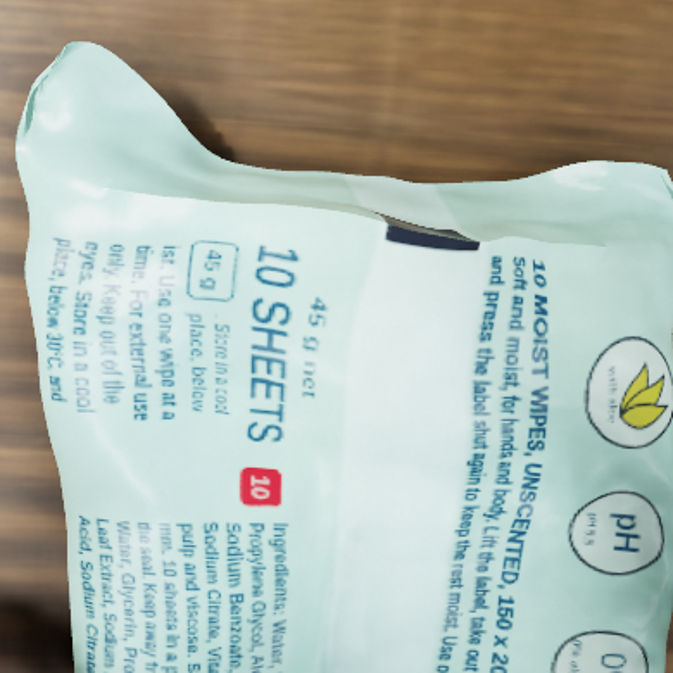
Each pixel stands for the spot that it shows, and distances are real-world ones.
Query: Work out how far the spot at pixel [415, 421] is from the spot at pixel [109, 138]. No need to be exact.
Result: approximately 5 cm
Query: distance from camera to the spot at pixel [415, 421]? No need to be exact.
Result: approximately 9 cm
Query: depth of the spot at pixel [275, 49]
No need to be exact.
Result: approximately 10 cm
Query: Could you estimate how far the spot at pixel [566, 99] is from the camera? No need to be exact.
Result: approximately 11 cm
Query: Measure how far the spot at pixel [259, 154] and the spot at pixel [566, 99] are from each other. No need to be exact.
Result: approximately 4 cm
